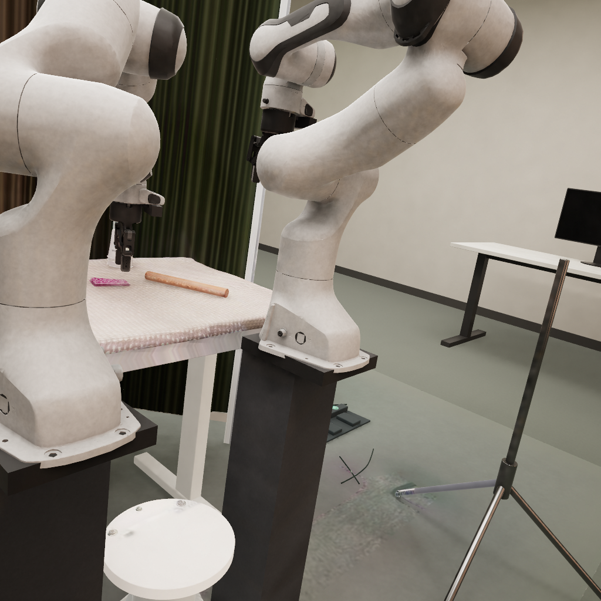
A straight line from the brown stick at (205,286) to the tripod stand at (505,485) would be 93 cm long.
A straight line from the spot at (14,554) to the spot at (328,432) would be 170 cm long.
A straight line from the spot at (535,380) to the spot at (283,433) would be 70 cm long.
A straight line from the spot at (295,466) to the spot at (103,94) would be 75 cm long.
